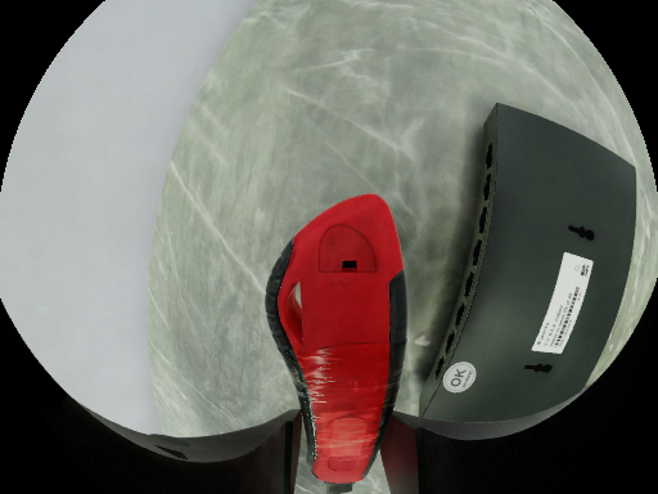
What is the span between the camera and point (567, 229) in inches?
2.33

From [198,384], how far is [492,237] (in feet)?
0.952

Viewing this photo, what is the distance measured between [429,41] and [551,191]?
0.110 metres

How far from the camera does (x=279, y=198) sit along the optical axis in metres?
0.134

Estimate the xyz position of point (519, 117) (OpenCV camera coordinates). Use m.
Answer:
(0.081, -0.055, 0.062)

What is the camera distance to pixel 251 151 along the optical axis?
139 millimetres

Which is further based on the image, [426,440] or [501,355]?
[501,355]

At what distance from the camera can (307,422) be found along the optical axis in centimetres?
6.5

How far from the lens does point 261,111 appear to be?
134 millimetres

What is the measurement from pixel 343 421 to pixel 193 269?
0.167 meters

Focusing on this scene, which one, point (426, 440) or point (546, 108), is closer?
point (426, 440)

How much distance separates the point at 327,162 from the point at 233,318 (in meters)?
0.129

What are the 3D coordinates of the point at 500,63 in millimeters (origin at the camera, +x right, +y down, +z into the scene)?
(101, -108, 77)

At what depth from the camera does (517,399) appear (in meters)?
0.069

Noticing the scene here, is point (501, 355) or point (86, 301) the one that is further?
point (86, 301)

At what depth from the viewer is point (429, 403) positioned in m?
0.087

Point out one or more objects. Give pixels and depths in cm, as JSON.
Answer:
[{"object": "red utility knife", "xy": [318, 342], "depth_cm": 5.9}, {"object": "black box", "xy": [522, 344], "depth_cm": 7.0}]

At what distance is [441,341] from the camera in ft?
0.353
